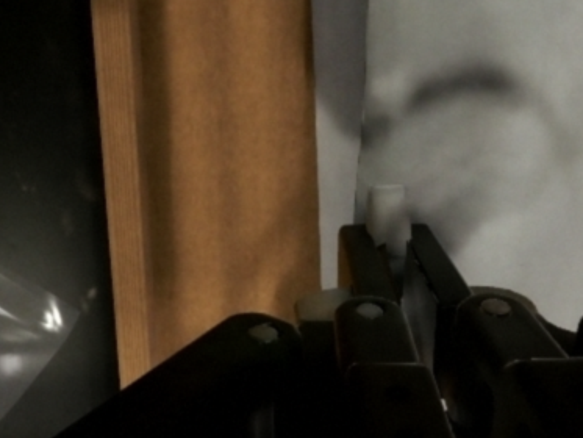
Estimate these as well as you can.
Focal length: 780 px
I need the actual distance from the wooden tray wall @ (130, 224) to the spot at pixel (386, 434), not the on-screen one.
10.5 centimeters.
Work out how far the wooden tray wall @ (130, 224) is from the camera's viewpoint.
18.3 centimeters.
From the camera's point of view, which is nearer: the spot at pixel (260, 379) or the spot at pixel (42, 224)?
The spot at pixel (260, 379).
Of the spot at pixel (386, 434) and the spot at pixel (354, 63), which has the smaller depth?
The spot at pixel (386, 434).
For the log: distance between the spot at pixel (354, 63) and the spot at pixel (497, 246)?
5.5 centimeters.
